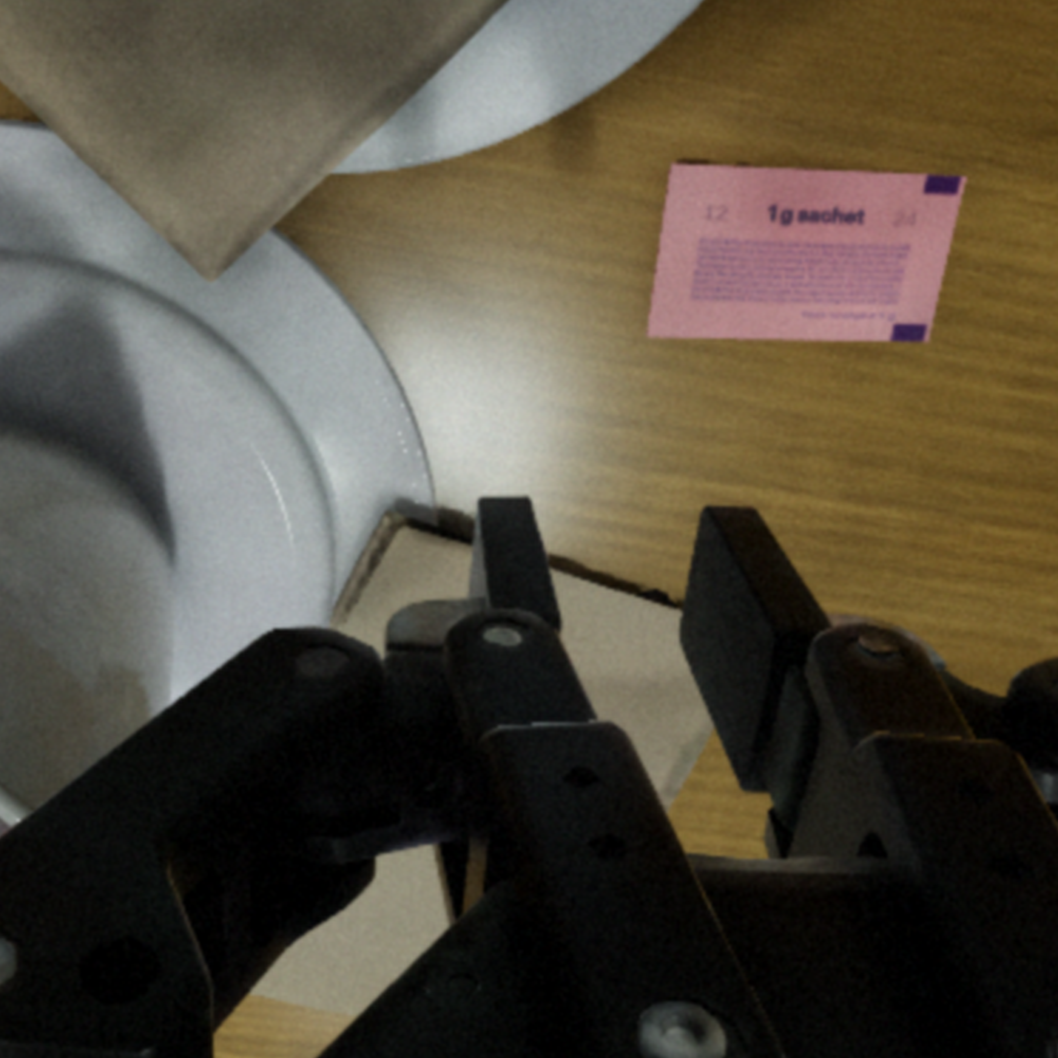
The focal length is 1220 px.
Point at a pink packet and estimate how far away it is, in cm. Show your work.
Position in the image: (817, 263)
Opposite edges: (660, 249), (946, 262)
Size in the image = √((946 − 660)² + (262 − 249)²) = 286 px
True size ≈ 6.0 cm
Depth = focal length × true size / size in the image = 1220 × 6.0 / 286 = 25.6 cm
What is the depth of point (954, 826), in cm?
9.3
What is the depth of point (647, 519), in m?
0.288
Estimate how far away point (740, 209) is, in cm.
25.1
